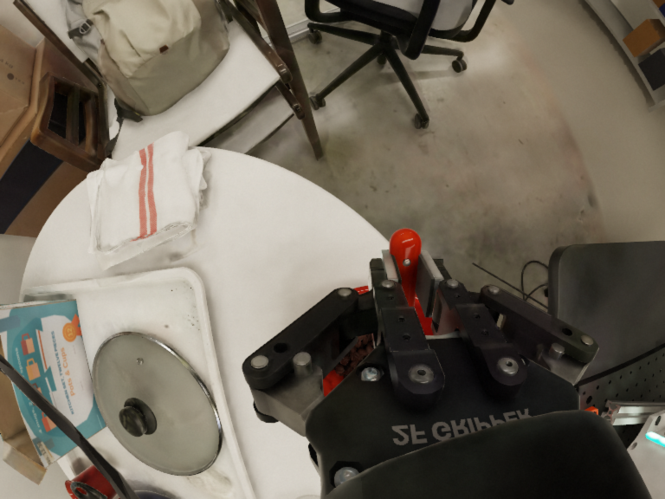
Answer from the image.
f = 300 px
- depth reading for pixel 280,293: 0.35 m
- farther target (the glass pot lid at 180,403, the backpack at 188,45): the backpack
- viewer distance to the white towel at 149,196: 0.31 m
- camera range to the white cloth at 194,176: 0.32 m
